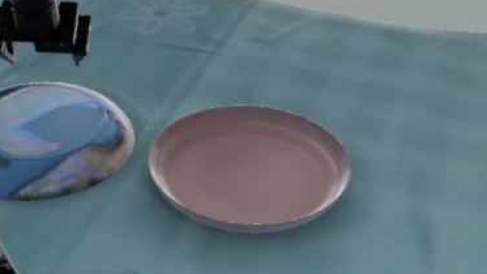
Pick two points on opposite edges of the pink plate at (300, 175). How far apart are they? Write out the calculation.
True size ≈ 25.0 cm
Opposite edges: (148, 168), (351, 168)
Apparent size = 351 − 148 = 203 px
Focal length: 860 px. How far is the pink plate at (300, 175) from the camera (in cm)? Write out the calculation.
Depth = focal length × true size ÷ apparent size = 860 × 25.0 ÷ 203 = 105.9 cm
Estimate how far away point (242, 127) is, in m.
1.166
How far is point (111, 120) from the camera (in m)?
1.133
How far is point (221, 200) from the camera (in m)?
1.032
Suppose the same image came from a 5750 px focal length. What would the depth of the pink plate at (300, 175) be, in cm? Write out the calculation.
Depth = focal length × true size ÷ apparent size = 5750 × 25.0 ÷ 203 = 708.1 cm
